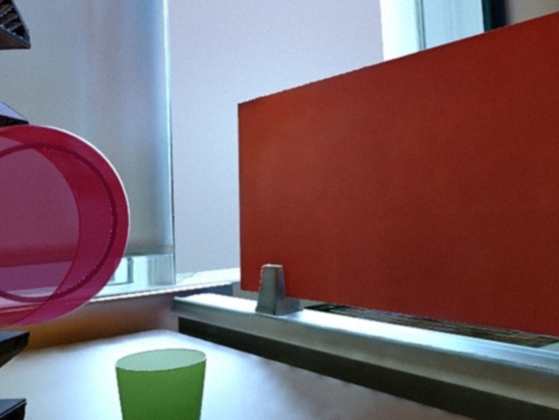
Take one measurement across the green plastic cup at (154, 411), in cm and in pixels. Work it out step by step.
True size ≈ 6.5 cm
Edges: (121, 411), (201, 411)
Size in the image = 201 - 121 = 80 px
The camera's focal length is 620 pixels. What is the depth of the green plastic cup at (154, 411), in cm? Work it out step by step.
Distance = focal length · true size / size in the image = 620 · 6.5 / 80 = 50.4 cm
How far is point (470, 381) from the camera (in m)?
0.618
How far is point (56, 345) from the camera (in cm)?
101.3
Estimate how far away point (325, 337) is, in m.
0.796
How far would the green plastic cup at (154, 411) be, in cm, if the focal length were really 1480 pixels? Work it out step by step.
Distance = focal length · true size / size in the image = 1480 · 6.5 / 80 = 120.2 cm
